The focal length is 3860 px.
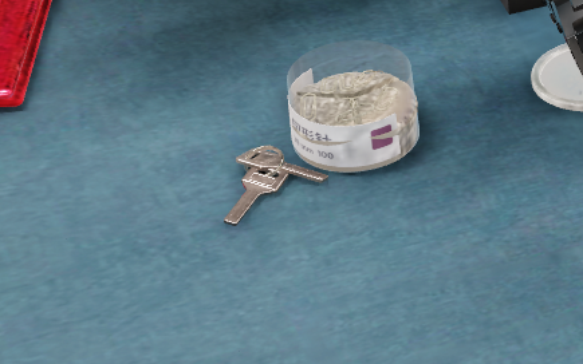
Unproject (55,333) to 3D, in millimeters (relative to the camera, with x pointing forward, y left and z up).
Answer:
(1687, 103, -66)

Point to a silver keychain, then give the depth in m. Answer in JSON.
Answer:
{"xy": [280, 169], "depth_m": 1.769}

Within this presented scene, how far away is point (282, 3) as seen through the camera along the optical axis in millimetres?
1899

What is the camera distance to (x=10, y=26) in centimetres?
188.4

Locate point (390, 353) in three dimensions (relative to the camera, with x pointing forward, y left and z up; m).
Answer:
(1.649, -0.042, -0.074)

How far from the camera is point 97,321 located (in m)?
1.691

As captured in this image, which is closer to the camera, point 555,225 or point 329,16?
point 555,225

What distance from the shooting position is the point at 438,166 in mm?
1765

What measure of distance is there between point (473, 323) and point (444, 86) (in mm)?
192

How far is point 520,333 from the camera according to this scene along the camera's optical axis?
5.417 feet

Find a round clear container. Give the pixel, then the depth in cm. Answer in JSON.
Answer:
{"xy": [379, 153], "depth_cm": 176.2}

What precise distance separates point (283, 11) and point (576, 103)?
0.177 m

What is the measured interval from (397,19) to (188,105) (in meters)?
0.118

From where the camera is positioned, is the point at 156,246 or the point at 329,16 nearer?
the point at 156,246

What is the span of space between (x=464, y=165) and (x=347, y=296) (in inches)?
4.33

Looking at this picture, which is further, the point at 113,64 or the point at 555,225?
the point at 113,64

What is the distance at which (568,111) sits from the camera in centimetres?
179.1

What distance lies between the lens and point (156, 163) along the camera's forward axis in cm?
179.1

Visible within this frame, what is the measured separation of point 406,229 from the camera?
172.5 centimetres
